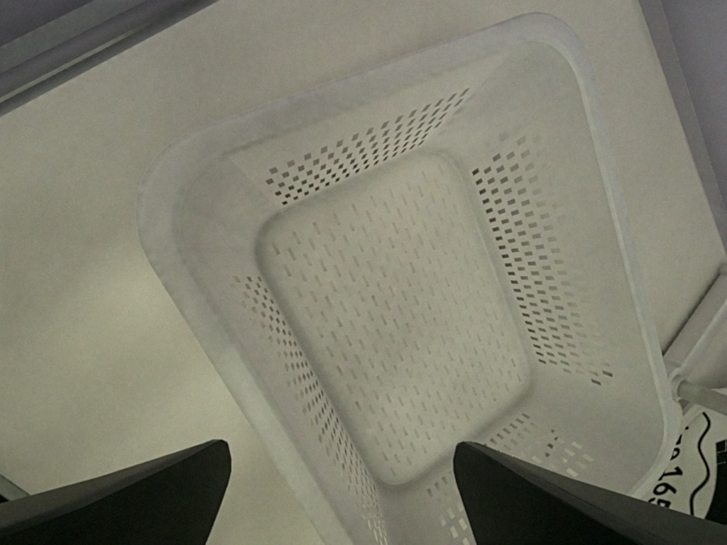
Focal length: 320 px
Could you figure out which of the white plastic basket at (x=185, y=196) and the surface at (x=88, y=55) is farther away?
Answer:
The surface at (x=88, y=55)
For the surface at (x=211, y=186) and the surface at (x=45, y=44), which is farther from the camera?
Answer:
The surface at (x=45, y=44)
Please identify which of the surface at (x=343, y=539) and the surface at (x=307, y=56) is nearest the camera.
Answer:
The surface at (x=343, y=539)
